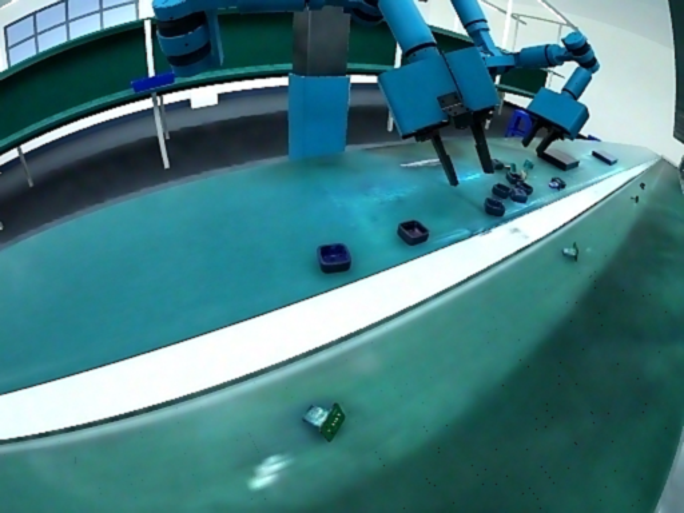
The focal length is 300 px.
What distance separates the black block @ (559, 160) from the camera? Answer in a sentence.
Answer:
The black block @ (559, 160) is at a depth of 65.8 centimeters.
How do the dark square housing @ (327, 254) and the board @ (322, 416) compare, which is closer to the camera? Answer in a sentence.
Answer:
Between the dark square housing @ (327, 254) and the board @ (322, 416), the one closer to the camera is the board.
What's the distance from my viewpoint to the spot at pixel (144, 364)? Answer in a sentence.
Answer:
The spot at pixel (144, 364) lies at roughly 19.5 centimeters from the camera.
Could you estimate how far the white rail @ (146, 380) is from the camera? Answer in a sentence.
Answer:
The camera's distance to the white rail @ (146, 380) comes out to 18.5 centimeters.
Estimate depth: the spot at pixel (250, 253). Answer in a sentence.
Answer:
The spot at pixel (250, 253) sits 31.3 centimeters from the camera.
Find how much deeper the spot at pixel (588, 273) is than the spot at pixel (442, 465) in this image. Answer in a sentence.
Answer:
The range offset of the spot at pixel (588, 273) beyond the spot at pixel (442, 465) is 16.6 centimeters.
Check whether the distance from the camera to the spot at pixel (72, 237) exceeds 22 centimeters. Answer yes or no.
Answer:
Yes
Could you estimate how far the spot at pixel (432, 282) is from the camera? Answer in a sentence.
Answer:
From the viewpoint of this photo, the spot at pixel (432, 282) is 28.9 centimeters away.
